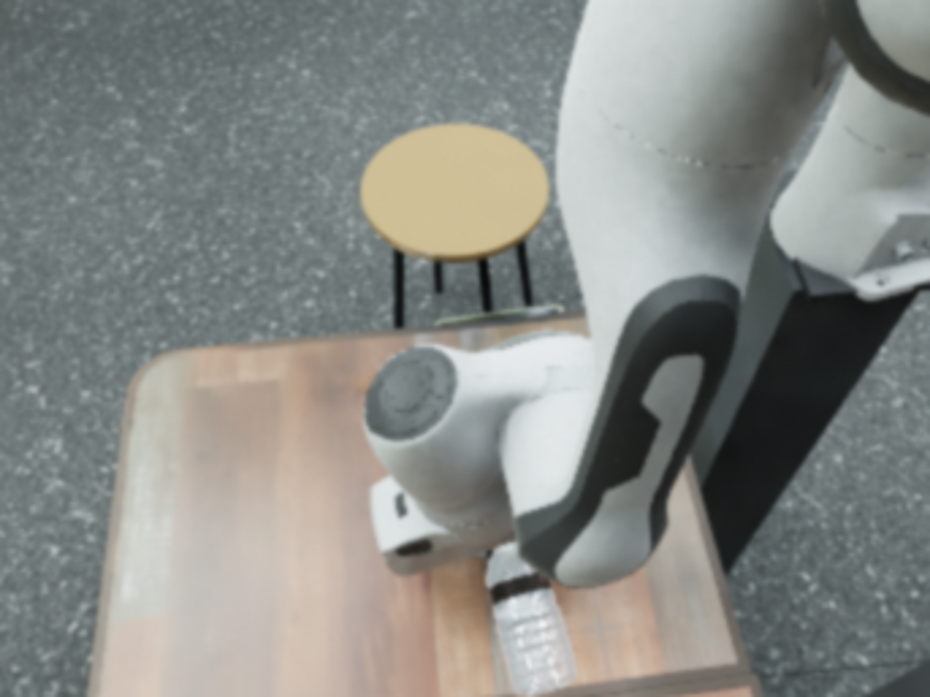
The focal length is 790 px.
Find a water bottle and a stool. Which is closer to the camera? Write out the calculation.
Water bottle: pixel (538, 673), depth ≈ 66.9 cm
Stool: pixel (456, 172), depth ≈ 140.4 cm
Depths: 66.9 < 140.4
Answer: water bottle
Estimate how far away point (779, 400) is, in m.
0.959
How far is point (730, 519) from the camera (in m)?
1.269
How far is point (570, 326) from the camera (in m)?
0.930
